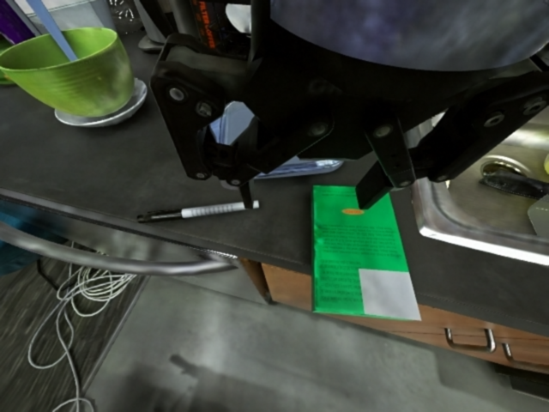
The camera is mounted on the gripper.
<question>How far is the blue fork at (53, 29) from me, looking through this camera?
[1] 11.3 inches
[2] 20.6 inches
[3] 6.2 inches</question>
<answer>1</answer>
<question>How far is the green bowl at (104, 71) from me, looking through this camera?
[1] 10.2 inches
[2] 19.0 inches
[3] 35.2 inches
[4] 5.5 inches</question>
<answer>1</answer>
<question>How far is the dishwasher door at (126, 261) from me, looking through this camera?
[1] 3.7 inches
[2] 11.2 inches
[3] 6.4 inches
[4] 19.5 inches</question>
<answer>2</answer>
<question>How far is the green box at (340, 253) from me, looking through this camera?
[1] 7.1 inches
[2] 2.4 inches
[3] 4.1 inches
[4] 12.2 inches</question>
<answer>1</answer>
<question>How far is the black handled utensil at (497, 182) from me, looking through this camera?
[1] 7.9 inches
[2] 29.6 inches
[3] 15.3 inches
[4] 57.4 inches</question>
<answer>3</answer>
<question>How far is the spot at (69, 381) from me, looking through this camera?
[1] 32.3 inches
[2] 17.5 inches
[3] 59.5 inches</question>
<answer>1</answer>
